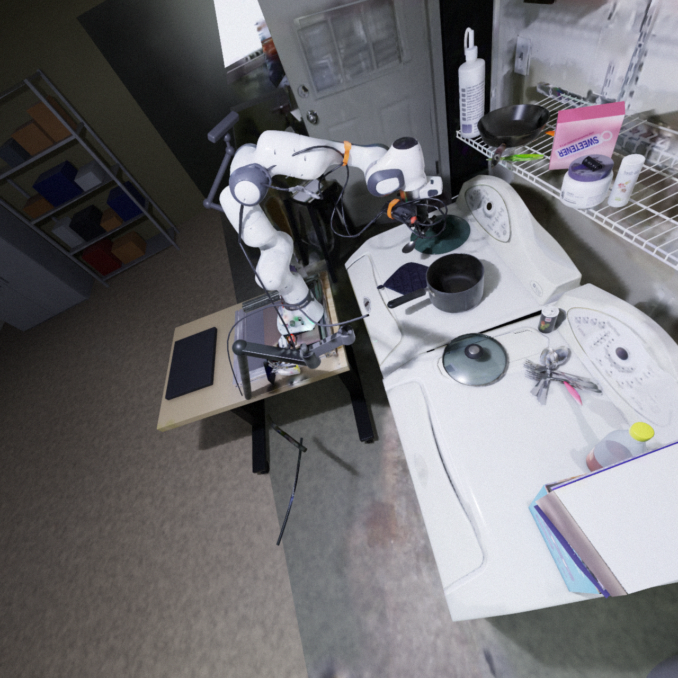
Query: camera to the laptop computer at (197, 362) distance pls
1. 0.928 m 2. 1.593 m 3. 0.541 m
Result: 2
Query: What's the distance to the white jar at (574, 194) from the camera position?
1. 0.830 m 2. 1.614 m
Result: 1
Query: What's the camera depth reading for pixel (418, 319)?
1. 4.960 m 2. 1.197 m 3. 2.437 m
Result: 2
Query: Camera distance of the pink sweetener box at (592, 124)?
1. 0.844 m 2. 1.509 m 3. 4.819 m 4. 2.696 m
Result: 1
